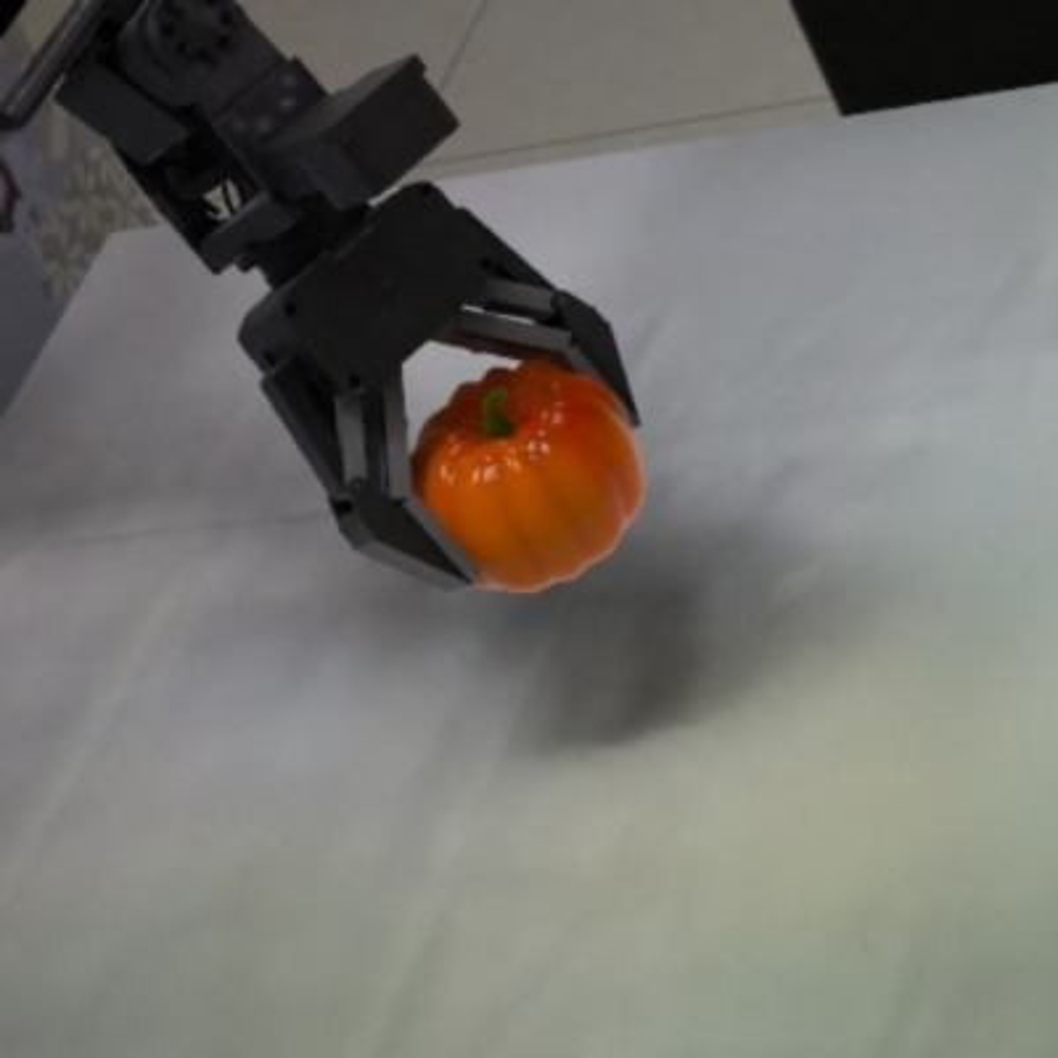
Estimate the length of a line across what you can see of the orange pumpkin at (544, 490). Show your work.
Real span ≈ 8.3 cm
Endpoints: (474, 381), (591, 563)
Span in the image = √((591 − 474)² + (563 − 381)²) = 216 px
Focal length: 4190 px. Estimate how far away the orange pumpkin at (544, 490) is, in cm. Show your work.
Distance from the camera = focal length × real span / span in the image = 4190 × 8.3 / 216 = 161.0 cm
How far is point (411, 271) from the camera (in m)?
1.499
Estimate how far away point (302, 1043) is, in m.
1.511
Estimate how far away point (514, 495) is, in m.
1.491
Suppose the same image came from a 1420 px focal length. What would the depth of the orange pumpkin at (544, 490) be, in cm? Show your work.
Distance from the camera = focal length × real span / span in the image = 1420 × 8.3 / 216 = 54.6 cm
